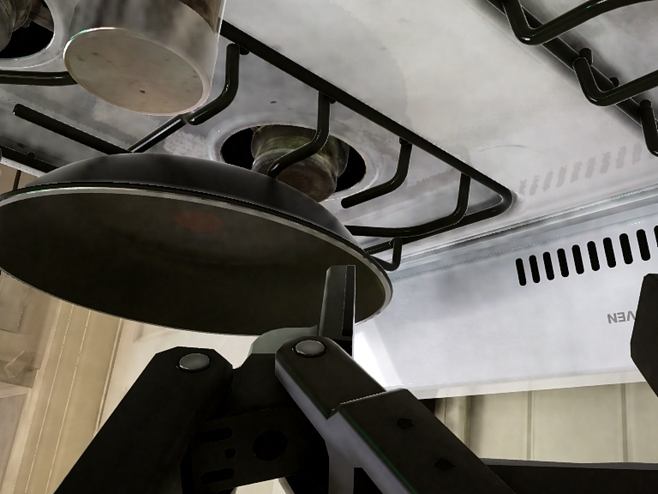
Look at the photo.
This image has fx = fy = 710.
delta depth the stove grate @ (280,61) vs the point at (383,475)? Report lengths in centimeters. roughly 27 centimetres
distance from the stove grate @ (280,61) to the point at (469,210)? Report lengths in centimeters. roughly 21 centimetres
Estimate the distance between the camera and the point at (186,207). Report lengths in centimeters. roughly 46 centimetres
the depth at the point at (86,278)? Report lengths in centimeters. roughly 54 centimetres
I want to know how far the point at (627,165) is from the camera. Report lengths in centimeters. roughly 42 centimetres
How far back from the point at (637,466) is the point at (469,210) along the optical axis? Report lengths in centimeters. roughly 42 centimetres
